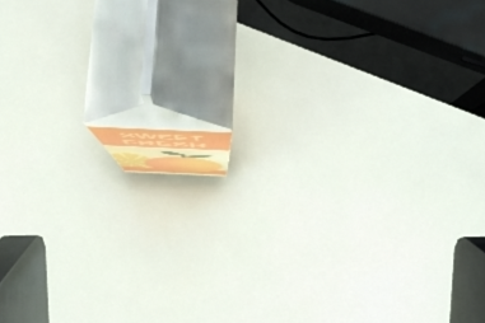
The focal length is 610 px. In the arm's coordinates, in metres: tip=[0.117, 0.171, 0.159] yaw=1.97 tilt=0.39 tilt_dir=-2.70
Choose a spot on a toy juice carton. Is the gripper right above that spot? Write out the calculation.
Toy juice carton: pixel (141, 37)
Where the gripper would land: (230, 279)
Gap right in the image ~ -0.023 m
Gap up in the image ~ 0.056 m
Image right, in the arm's axes = (cos(yaw), sin(yaw)) = (cos(1.97), sin(1.97)) = (-0.389, 0.921)
Image up, in the arm's axes = (-sin(yaw), cos(yaw)) = (-0.921, -0.389)
Move = gap right * image right + gap up * image up = -0.023 * (-0.389, 0.921) + 0.056 * (-0.921, -0.389) = (-0.043, -0.043) m
Goal = tip + move = (0.117, 0.171) + (-0.043, -0.043) = (0.074, 0.128) m
Length of the move = sqrt((-0.043)**2 + (-0.043)**2) = 0.061 m
Lined up (within 0.02 m)? 0.061 >= 0.02, so no
